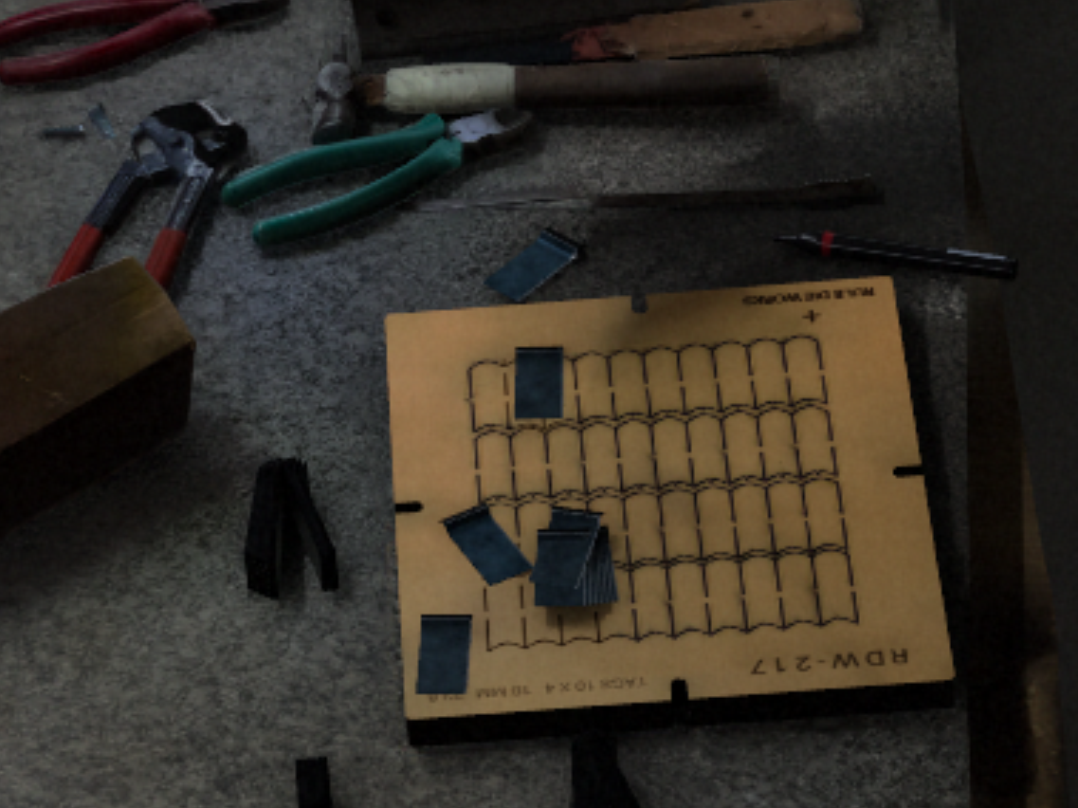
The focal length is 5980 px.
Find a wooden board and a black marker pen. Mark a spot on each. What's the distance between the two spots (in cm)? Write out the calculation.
Wooden board: pixel (732, 405), depth ≈ 288.5 cm
Black marker pen: pixel (900, 254), depth ≈ 297.4 cm
Offset across the image ≈ 11.8 cm
Depth offset = 297.4 − 288.5 = 8.9 cm
Total distance = √(offset across the image² + depth offset²) = √(11.8² + 8.9²) = 14.8 cm
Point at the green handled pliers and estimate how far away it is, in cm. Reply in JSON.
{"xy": [450, 140], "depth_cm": 307.1}
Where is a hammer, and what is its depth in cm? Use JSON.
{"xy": [632, 83], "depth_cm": 306.8}
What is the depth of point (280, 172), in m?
3.06
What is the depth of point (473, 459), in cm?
287.1
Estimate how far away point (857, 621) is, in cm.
276.6
